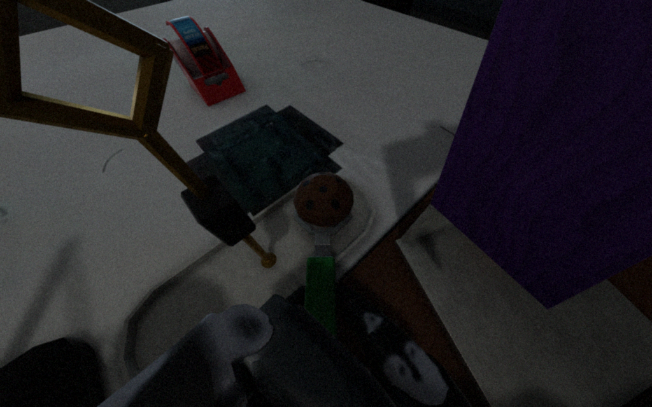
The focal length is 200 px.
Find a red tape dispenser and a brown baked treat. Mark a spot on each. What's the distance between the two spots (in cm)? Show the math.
Red tape dispenser: pixel (200, 60), depth ≈ 25.1 cm
Brown baked treat: pixel (317, 206), depth ≈ 14.3 cm
Gap across the image ≈ 23.9 cm
Depth gap = 25.1 − 14.3 = 10.8 cm
Total distance = √(gap across the image² + depth gap²) = √(23.9² + 10.8²) = 26.2 cm
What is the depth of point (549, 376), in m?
0.12
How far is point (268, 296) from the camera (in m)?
0.15
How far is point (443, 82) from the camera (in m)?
0.30
